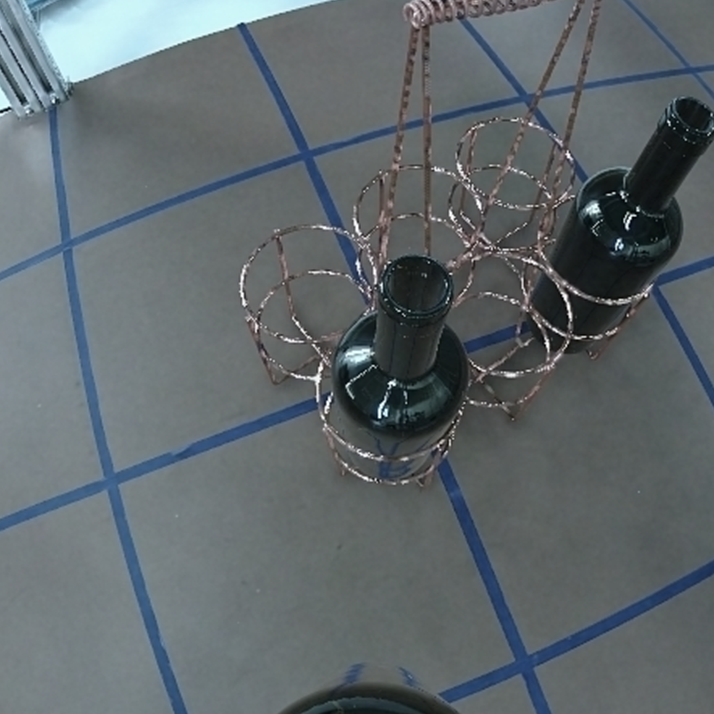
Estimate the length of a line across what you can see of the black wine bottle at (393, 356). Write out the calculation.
Physical size ≈ 6.6 cm
Opposite edges: (331, 369), (461, 343)
Size in the image = sqrt((461 - 331)^2 + (369 - 343)^2) = 133 px
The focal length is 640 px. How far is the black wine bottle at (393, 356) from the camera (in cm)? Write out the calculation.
Distance = focal length * physical size / size in the image = 640 * 6.6 / 133 = 31.8 cm
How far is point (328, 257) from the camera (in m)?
0.53
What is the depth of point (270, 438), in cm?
47.9
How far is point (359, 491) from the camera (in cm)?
46.6
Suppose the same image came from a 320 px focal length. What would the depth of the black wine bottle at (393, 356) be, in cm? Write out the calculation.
Distance = focal length * physical size / size in the image = 320 * 6.6 / 133 = 15.9 cm
